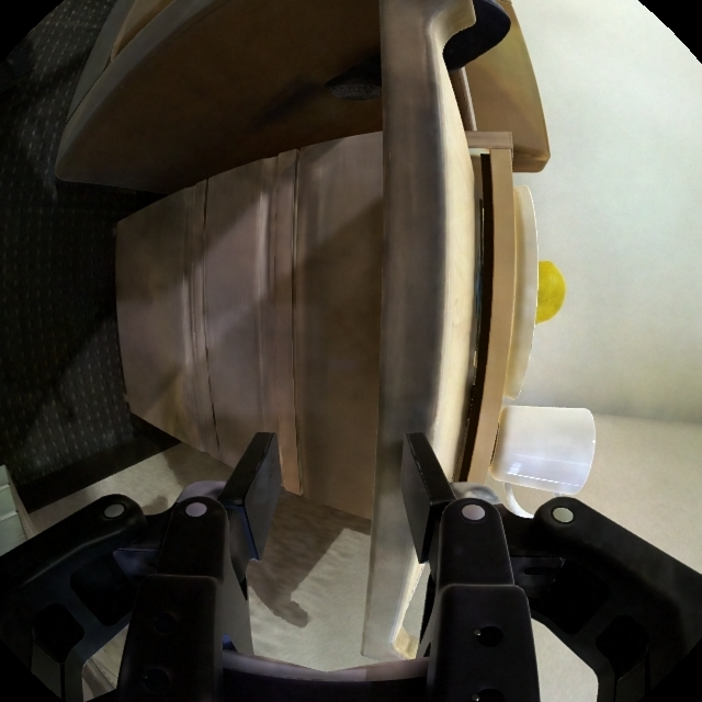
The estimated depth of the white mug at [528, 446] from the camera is 24.8 centimeters.
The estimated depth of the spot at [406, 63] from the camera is 7.4 centimeters.
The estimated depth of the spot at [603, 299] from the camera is 72.5 centimeters.
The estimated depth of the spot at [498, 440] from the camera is 26.8 centimeters.
